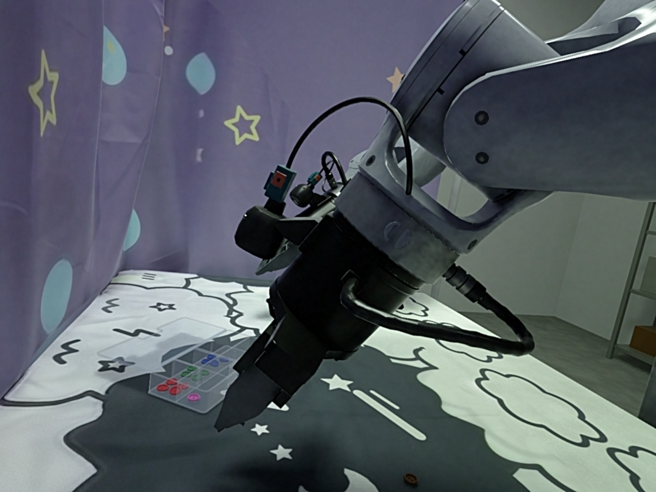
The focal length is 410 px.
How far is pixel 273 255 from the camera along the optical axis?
25.3 centimetres

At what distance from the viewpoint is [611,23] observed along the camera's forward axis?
21.4 centimetres

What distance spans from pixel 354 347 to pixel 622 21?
220 millimetres

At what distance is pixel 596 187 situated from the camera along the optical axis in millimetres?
178

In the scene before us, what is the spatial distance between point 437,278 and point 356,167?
1.442ft

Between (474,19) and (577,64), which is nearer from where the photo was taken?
(577,64)

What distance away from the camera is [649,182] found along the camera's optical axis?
0.553 feet

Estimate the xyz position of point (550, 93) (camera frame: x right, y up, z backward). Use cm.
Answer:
(9.0, 6.2, -16.6)

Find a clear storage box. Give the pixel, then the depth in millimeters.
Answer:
(192, 360), 438 millimeters

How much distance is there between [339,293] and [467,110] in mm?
110

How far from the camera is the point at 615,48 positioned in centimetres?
15.4

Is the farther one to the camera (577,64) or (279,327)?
(279,327)

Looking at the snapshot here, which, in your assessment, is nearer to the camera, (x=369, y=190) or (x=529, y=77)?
(x=529, y=77)

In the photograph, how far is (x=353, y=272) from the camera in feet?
0.71

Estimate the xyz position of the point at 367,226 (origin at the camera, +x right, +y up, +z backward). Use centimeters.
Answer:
(2.0, 1.0, -20.9)

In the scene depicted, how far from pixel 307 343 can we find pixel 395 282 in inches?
2.23

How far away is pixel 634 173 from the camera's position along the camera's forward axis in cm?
16.8

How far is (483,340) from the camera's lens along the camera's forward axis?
0.599 ft
